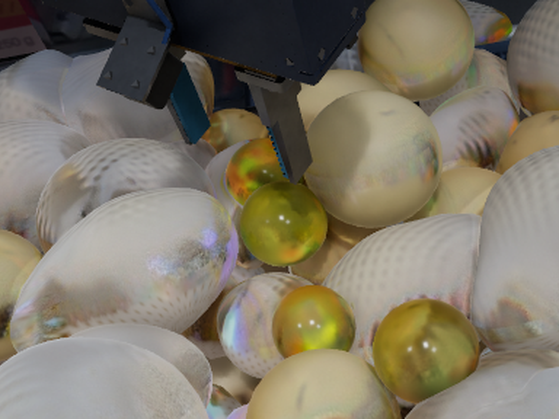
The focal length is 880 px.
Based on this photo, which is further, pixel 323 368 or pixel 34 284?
pixel 34 284

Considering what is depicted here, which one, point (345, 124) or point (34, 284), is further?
point (345, 124)

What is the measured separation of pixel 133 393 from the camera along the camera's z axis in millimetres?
344

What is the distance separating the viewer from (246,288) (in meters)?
0.51

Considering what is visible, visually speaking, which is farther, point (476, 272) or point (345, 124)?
point (345, 124)

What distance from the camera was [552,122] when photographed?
57.2 cm

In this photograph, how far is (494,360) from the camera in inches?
16.87

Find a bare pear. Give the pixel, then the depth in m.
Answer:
(355, 176), 0.491 m

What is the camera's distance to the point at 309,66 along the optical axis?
1.120 ft

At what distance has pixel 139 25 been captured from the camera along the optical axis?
38.0 cm

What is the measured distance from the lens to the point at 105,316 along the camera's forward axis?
0.44 m

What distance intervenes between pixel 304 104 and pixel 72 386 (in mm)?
293

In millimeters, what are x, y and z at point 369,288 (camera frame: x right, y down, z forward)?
(48, 42, 470)

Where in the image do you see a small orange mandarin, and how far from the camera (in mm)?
(296, 329), 453 mm

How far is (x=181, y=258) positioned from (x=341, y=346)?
9.6 cm

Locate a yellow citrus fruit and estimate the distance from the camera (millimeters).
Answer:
(428, 354), 409 millimeters

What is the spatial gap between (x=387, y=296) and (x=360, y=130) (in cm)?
9.5

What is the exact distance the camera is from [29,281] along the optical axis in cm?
45.9

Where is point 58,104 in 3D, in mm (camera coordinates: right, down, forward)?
(-157, -75, 626)

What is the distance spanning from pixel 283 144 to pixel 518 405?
16.2 cm
